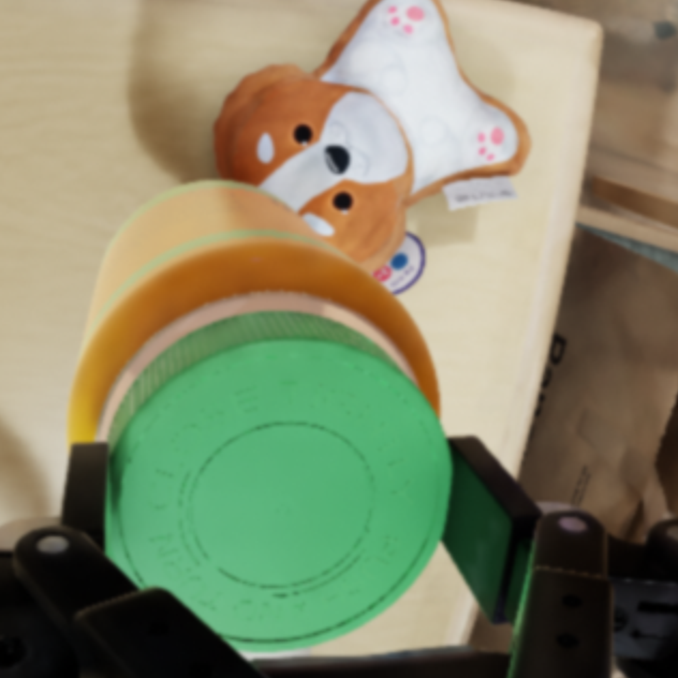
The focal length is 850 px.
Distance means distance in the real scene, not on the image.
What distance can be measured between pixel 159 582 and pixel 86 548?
0.168 feet

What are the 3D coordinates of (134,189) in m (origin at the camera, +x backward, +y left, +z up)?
(-0.403, 0.099, 0.073)

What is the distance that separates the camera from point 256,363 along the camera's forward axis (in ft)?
0.50

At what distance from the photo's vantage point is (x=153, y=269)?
19.0cm

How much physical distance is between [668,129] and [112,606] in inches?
53.37

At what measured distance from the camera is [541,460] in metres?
0.55

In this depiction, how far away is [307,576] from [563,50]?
1.144 feet

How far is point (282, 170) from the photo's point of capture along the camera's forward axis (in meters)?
0.37

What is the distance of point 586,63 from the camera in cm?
43.0

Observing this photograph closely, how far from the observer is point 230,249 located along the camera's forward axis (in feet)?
0.60

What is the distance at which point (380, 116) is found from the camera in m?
0.36

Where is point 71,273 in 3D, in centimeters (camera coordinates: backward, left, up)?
(-40.9, 13.3, 3.3)

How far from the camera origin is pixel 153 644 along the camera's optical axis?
3.47 inches

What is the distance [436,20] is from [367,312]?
9.25 inches
